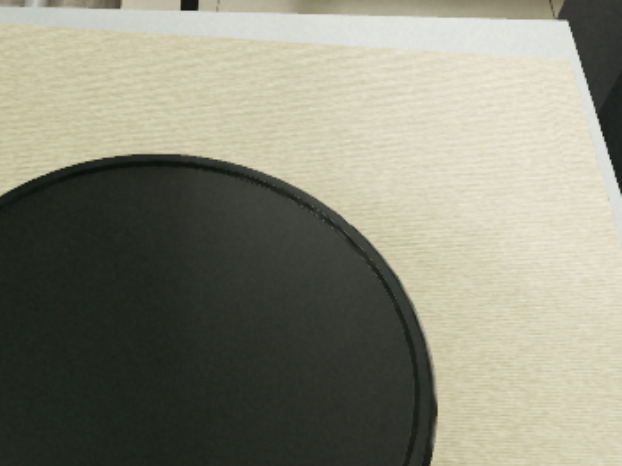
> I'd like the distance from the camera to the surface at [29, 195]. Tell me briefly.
About 17.4 cm from the camera.
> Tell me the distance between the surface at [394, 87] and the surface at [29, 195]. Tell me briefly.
~29.0 cm
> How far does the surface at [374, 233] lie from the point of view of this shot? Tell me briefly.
38.8 cm or so.
